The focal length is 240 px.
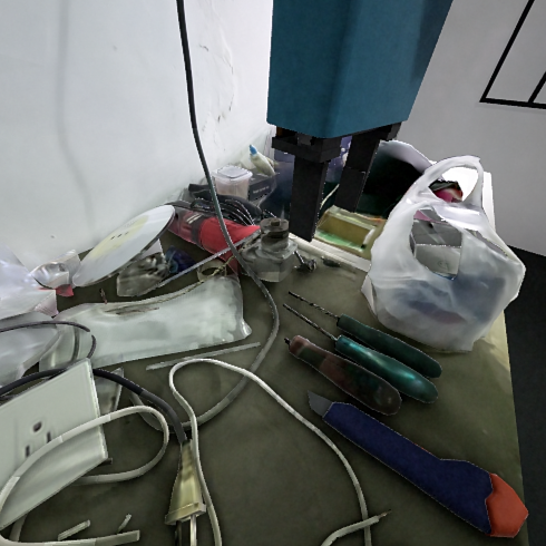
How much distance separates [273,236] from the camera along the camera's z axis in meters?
0.35

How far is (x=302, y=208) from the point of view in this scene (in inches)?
7.45

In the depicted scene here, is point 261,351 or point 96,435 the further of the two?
point 261,351

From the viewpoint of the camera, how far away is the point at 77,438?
0.19 m

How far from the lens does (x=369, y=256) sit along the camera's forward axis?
506 millimetres

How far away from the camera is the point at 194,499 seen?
0.18 m

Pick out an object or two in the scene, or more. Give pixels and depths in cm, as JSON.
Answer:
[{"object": "white plastic bag", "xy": [455, 291], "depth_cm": 25.5}, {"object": "blue utility knife", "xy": [467, 478], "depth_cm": 20.4}]

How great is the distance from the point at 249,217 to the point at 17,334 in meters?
0.32

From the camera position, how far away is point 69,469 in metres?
0.18

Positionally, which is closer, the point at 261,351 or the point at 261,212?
the point at 261,351

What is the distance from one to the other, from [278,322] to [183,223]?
0.820 feet

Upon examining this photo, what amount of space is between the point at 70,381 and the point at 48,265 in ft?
0.58

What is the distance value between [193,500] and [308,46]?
292 millimetres

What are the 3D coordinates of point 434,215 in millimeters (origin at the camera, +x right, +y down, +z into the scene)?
(203, -72, 303)

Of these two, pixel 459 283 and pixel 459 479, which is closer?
pixel 459 479

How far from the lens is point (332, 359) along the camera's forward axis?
10.65 inches

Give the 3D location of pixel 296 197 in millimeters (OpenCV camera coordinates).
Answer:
(19, -58, 187)

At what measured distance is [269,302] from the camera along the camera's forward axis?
1.164 ft
